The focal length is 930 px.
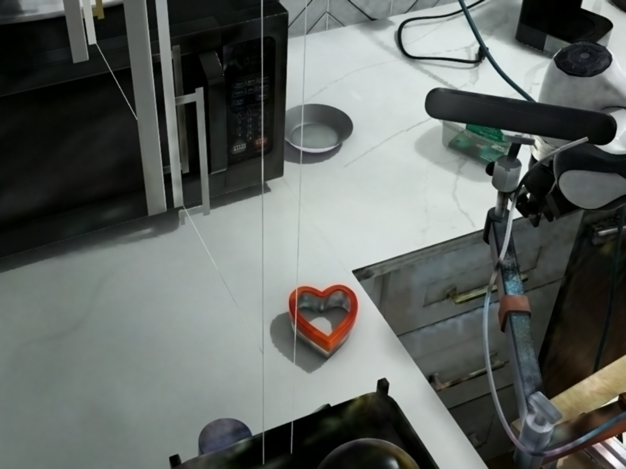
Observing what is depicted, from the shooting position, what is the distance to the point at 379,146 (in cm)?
161.3

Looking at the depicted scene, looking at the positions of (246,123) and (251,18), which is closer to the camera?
(251,18)

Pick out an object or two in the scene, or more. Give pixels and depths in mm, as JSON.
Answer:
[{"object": "dark teal power cable", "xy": [609, 313], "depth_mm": 1666}]

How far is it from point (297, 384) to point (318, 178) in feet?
1.413

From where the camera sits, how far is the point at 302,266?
139.2 cm

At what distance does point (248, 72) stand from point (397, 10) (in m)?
0.699

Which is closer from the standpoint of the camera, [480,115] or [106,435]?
[480,115]

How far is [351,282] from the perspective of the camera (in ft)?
4.498

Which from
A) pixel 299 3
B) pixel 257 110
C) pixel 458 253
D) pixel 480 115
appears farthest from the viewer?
pixel 299 3

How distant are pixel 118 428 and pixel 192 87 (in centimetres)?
47.9

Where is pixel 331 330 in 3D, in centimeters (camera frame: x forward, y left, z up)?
(130.1, -2.6, -13.5)

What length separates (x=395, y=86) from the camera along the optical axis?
5.748 ft

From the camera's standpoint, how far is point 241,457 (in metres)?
0.874

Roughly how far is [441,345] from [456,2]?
0.775 meters

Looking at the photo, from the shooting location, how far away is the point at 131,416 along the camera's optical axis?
1184 millimetres

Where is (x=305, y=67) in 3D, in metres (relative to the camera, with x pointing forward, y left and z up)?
(1.789, 0.014, 0.323)

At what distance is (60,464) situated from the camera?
1.129 metres

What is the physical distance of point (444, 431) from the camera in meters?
1.183
